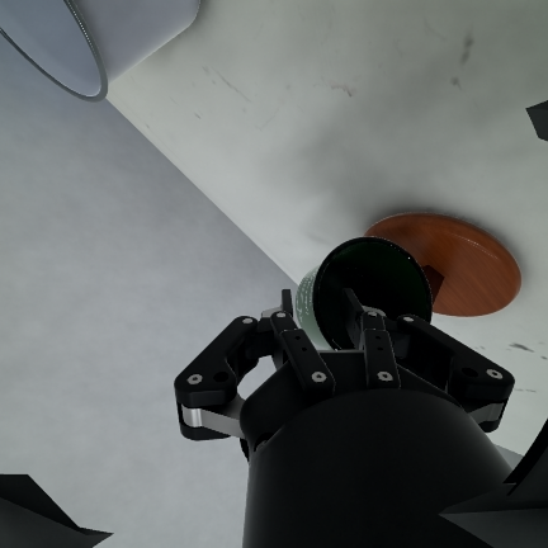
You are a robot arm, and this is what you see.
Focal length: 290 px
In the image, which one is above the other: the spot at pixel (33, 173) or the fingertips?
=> the spot at pixel (33, 173)
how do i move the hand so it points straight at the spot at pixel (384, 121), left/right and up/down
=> right 5.1 cm, up 12.1 cm
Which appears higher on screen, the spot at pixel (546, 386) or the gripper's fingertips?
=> the gripper's fingertips
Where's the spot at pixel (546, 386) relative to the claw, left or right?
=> right
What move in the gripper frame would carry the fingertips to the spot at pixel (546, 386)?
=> right 31.5 cm, down 17.4 cm, forward 9.4 cm
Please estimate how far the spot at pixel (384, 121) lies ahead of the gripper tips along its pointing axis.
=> 4.0 cm
